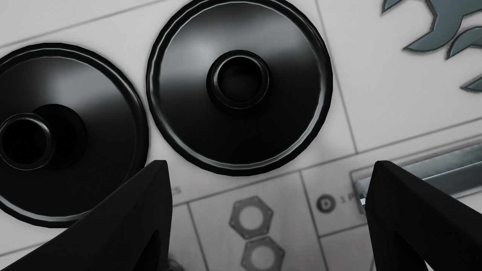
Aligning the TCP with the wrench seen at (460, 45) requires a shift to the right.
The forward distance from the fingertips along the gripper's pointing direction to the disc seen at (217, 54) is 8 centimeters.
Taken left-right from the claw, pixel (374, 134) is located 5 centimeters right.
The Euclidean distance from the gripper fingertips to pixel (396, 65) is 10 centimeters.
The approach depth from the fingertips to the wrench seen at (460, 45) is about 8 centimeters.
